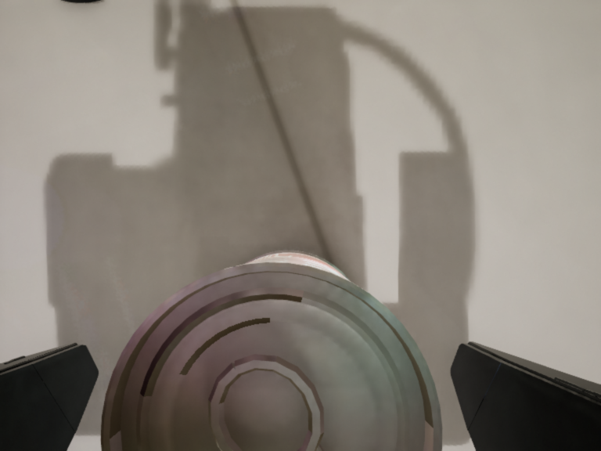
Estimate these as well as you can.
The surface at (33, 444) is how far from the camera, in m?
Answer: Estimated at 0.079 m.
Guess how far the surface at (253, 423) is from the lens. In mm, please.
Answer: Approximately 70 mm.
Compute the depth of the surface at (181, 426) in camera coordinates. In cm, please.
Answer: The depth is 7.0 cm.
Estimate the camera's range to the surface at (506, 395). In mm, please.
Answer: Roughly 76 mm from the viewpoint.
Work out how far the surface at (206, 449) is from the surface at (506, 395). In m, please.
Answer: roughly 0.054 m
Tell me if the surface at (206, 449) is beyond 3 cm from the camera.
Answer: yes
